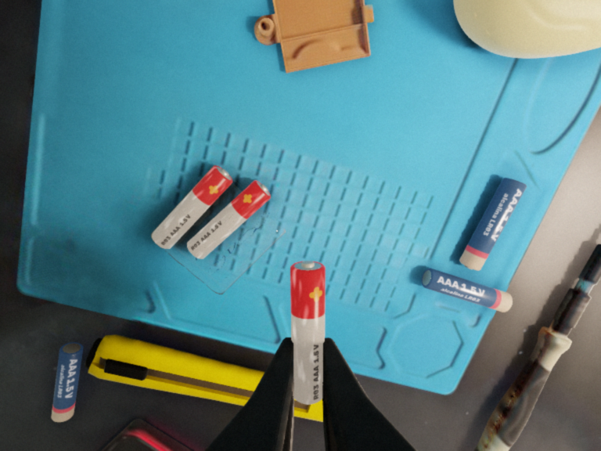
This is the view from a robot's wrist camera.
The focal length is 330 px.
Query: How long is the blue battery seen at (498, 214) in actual size (centimeters)? Reply in plain English.
Result: Roughly 4.3 cm.
Query: For this photo, is the blue battery seen at (498, 214) or the red white battery seen at (305, 314) closer to the camera? Reply in plain English.
Result: Looks like the red white battery.
Query: Guess how far the yellow utility knife is from the lens. (in centimeters) Reply in plain English.
Result: It's roughly 16.5 cm from the lens.
